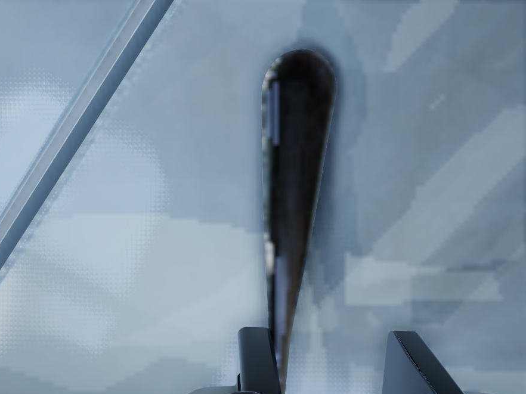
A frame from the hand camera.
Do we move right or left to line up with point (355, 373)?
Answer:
right
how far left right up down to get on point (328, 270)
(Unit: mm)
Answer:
2 mm right; 22 mm up
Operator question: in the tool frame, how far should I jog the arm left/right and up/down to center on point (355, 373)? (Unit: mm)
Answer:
12 mm right; 10 mm down
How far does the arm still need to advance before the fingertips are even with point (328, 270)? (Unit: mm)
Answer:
about 8 mm
